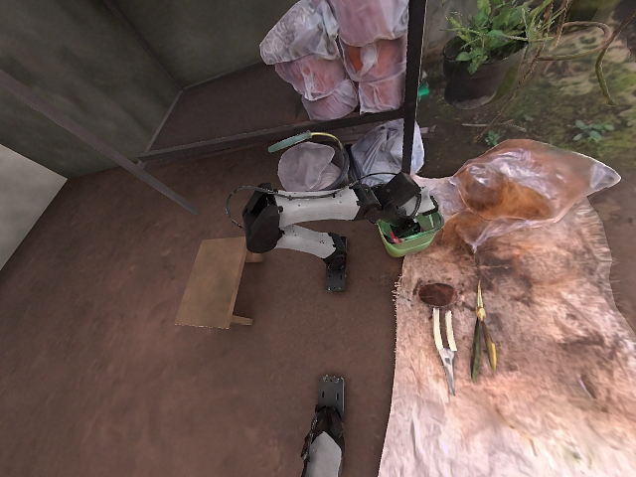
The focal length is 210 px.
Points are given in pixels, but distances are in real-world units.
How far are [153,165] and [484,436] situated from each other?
1.336 m

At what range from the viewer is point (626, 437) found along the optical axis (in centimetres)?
42.4

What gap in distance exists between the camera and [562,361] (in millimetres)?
495

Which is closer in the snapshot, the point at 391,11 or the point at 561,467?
the point at 391,11

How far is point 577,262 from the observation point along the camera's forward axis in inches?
22.05

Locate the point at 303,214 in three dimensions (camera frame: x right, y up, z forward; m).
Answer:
(-0.029, 0.050, 0.440)

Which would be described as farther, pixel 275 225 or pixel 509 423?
pixel 509 423

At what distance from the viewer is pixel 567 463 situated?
1.418 ft

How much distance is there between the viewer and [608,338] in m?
0.482

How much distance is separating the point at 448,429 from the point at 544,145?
799mm

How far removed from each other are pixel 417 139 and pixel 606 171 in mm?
483

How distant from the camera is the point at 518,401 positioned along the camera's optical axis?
0.489 m

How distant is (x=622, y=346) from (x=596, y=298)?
0.344 ft

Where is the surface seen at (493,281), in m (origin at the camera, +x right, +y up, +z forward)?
(0.489, -0.120, 0.599)

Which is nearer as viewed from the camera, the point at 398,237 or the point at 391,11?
the point at 391,11

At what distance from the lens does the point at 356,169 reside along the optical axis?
2.714 ft

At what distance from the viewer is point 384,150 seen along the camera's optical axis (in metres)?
0.756
